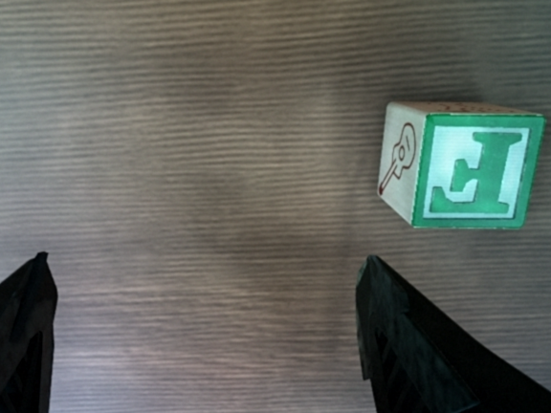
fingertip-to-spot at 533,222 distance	11.7cm
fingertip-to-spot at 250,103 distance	6.4cm
